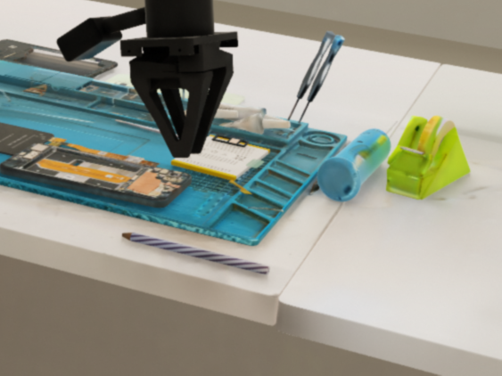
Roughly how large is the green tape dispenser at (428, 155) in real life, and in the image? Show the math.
Actual size ≈ 7.4 cm
Edge pixels: (428, 121), (428, 195)
Size in pixels = 195 − 121 = 74 px
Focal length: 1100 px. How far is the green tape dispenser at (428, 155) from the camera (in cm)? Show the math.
Depth = focal length × actual size ÷ size in pixels = 1100 × 7.4 ÷ 74 = 110.0 cm
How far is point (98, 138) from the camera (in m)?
1.10
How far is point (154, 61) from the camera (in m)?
0.91
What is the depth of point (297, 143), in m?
1.13
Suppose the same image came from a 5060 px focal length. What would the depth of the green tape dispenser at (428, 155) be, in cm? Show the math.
Depth = focal length × actual size ÷ size in pixels = 5060 × 7.4 ÷ 74 = 506.0 cm
